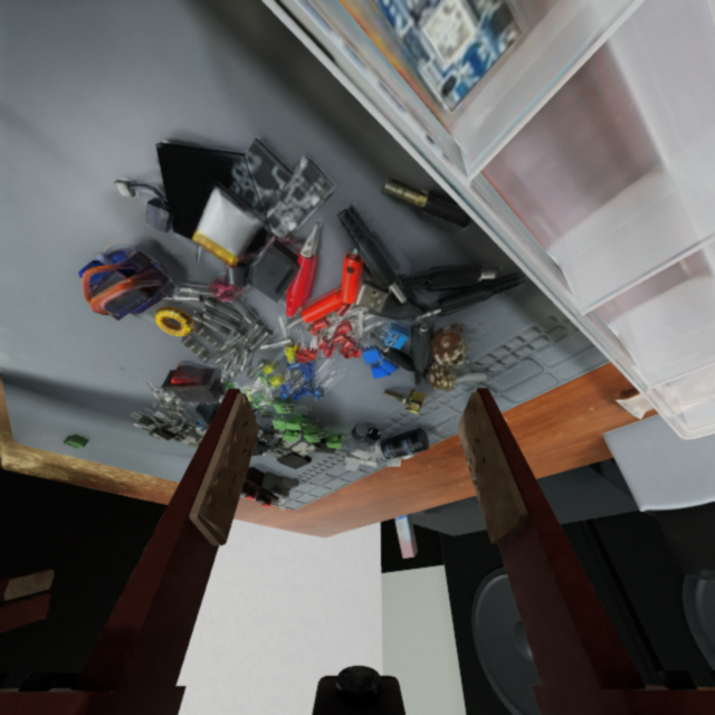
The scene depth at the surface at (x=267, y=142) is 10cm.
The 3D distance between the surface at (x=434, y=564) and the black audio jack plug at pixel (x=447, y=211) comes to 126cm.
Judging by eye, the dark blue electronic component at pixel (x=120, y=291) is 13cm from the camera.
